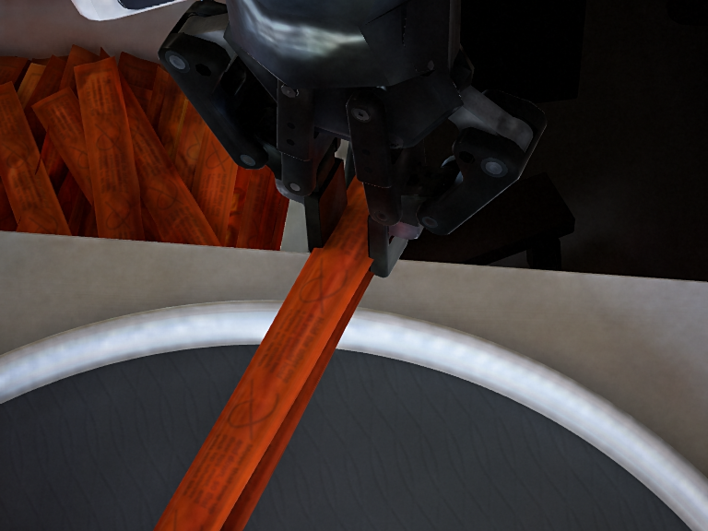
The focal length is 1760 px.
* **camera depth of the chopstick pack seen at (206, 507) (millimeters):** 594
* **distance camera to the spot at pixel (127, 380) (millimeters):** 715
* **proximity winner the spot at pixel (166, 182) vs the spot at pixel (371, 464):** spot at pixel (371, 464)
